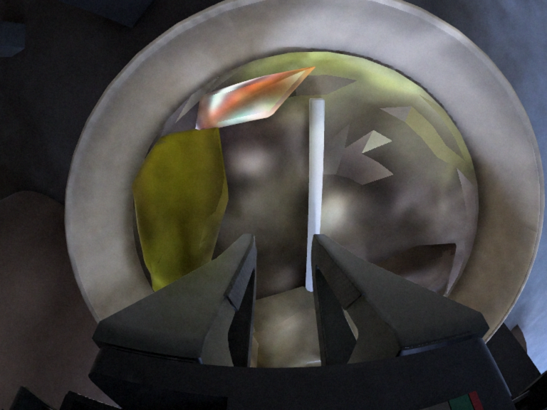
(1) How far away does the yellow peelings located at (180, 221) sit from the point where this was shot?
A) 106 millimeters B) 61 millimeters
Solution: A) 106 millimeters
(2) Can you tell how far the spot at pixel (404, 211) is from the camera?
A) 248 millimeters B) 117 millimeters C) 170 millimeters
Solution: B) 117 millimeters
(3) What distance separates the spot at pixel (469, 348) from the camera?
A) 64 millimeters B) 32 millimeters C) 8 millimeters D) 16 millimeters
Solution: B) 32 millimeters
(4) Calculate the distance from the yellow peelings located at (180, 221) to the spot at pixel (102, 400).
A) 96 millimeters B) 146 millimeters C) 220 millimeters
Solution: C) 220 millimeters
(5) Find the distance between the spot at pixel (471, 238) and the camera.
A) 119 millimeters B) 197 millimeters
Solution: A) 119 millimeters
(6) If I'm looking through this camera, how far away is the spot at pixel (102, 400)?
A) 165 millimeters B) 36 millimeters C) 77 millimeters D) 353 millimeters
Solution: A) 165 millimeters
(7) Could you tell me how far apart the spot at pixel (469, 348) and the spot at pixel (471, 238) really are?
A) 28 millimeters B) 57 millimeters C) 117 millimeters
Solution: C) 117 millimeters
